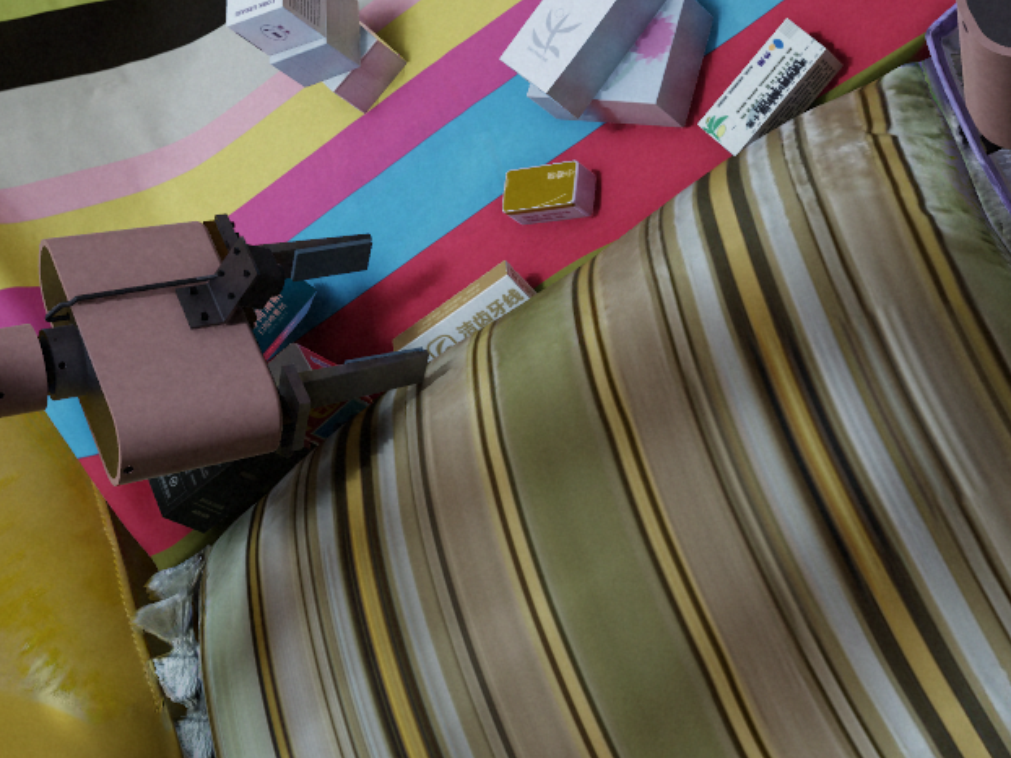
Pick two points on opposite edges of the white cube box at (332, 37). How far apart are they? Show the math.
True size ≈ 5.8 cm
Edges: (299, 83), (358, 1)
Apparent size = √((358 − 299)² + (83 − 1)²) = 101 px
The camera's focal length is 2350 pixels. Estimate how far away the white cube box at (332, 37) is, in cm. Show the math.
Depth = focal length × true size ÷ apparent size = 2350 × 5.8 ÷ 101 = 135.0 cm
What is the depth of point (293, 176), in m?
1.390
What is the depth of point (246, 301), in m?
1.175
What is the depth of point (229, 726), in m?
1.238
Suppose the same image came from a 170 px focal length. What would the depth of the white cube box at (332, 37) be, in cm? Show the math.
Depth = focal length × true size ÷ apparent size = 170 × 5.8 ÷ 101 = 9.8 cm
